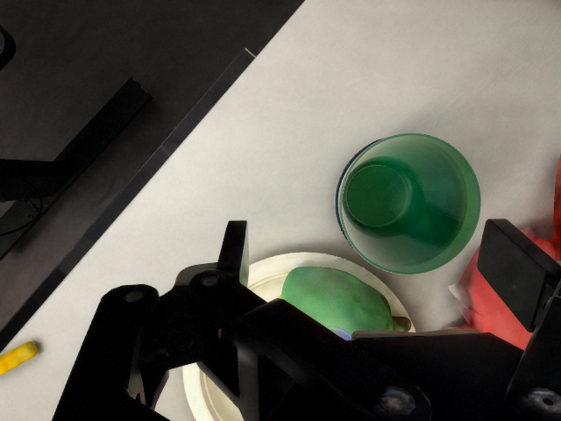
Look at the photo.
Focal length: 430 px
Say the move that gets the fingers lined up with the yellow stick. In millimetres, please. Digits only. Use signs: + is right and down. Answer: -229, +159
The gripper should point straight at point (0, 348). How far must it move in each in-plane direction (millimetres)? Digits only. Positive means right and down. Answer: -294, +208
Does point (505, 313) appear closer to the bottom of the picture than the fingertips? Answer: yes
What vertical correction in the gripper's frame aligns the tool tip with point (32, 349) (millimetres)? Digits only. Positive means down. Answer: +158
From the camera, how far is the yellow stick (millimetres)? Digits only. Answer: 333
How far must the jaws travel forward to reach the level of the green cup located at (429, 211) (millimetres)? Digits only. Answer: 108
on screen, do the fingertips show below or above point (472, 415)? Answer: above
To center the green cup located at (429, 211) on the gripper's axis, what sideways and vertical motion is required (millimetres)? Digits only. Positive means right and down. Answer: +70, +41
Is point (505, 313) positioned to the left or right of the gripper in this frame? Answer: right
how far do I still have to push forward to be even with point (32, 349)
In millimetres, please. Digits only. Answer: 112
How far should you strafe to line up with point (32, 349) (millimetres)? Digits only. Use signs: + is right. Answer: -223
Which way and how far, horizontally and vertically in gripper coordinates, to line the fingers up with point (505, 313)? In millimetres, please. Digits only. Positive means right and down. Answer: +127, +111
